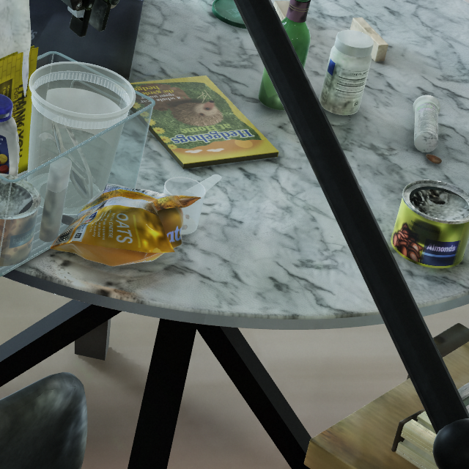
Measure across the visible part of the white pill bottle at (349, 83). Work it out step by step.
True span ≈ 5.1 cm
Endpoints: (324, 77), (364, 87)
Apparent span = √((364 − 324)² + (87 − 77)²) = 41 px
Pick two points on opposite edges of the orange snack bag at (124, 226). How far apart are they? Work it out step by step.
True span ≈ 8.4 cm
Endpoints: (119, 265), (130, 188)
Apparent span = √((130 − 119)² + (265 − 188)²) = 78 px
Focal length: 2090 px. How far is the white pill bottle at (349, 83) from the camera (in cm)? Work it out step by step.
Depth = focal length × true span / apparent span = 2090 × 5.1 / 41 = 260.0 cm
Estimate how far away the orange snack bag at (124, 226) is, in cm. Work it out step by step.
Depth = focal length × true span / apparent span = 2090 × 8.4 / 78 = 225.1 cm
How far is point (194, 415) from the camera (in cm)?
325.6
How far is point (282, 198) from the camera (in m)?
2.395
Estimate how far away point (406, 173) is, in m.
2.491
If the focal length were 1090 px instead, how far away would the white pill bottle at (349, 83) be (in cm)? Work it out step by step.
Depth = focal length × true span / apparent span = 1090 × 5.1 / 41 = 135.6 cm
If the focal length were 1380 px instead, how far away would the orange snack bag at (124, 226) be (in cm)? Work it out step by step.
Depth = focal length × true span / apparent span = 1380 × 8.4 / 78 = 148.6 cm
